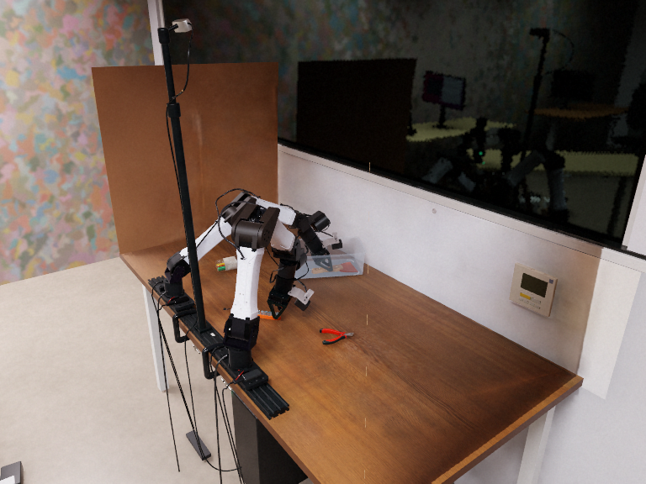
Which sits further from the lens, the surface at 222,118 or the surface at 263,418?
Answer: the surface at 222,118
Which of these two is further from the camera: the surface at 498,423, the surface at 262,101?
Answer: the surface at 262,101
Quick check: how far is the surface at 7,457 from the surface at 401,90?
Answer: ~7.1 feet
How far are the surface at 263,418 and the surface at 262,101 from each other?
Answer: ~5.0 feet
